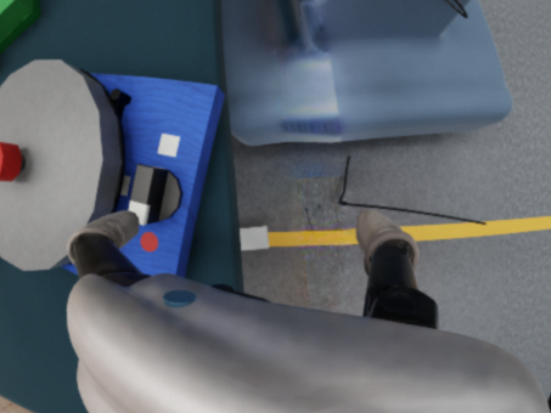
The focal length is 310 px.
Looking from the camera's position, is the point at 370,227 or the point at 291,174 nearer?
the point at 370,227

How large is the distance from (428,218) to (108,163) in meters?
0.967

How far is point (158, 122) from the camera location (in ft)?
0.644

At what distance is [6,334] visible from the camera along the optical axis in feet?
0.805

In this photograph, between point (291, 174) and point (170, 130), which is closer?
point (170, 130)

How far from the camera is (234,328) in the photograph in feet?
0.154

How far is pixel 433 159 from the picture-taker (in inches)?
36.06

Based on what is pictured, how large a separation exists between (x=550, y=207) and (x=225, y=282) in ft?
4.253

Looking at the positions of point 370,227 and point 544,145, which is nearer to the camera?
point 370,227

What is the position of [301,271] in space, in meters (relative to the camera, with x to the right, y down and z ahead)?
(0.082, 0.204, 0.963)

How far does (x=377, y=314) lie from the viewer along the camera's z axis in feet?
0.219

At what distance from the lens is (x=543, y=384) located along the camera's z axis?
909 mm

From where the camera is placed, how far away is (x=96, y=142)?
16.3 cm

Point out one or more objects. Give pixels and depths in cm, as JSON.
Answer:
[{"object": "pan lid", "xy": [72, 152], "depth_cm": 16.5}]

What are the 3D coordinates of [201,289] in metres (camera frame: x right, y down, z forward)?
(-0.015, 0.017, 0.060)

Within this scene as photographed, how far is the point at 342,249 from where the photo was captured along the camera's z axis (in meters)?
0.951

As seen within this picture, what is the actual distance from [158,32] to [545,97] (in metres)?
1.381

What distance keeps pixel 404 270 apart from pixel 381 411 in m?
0.063
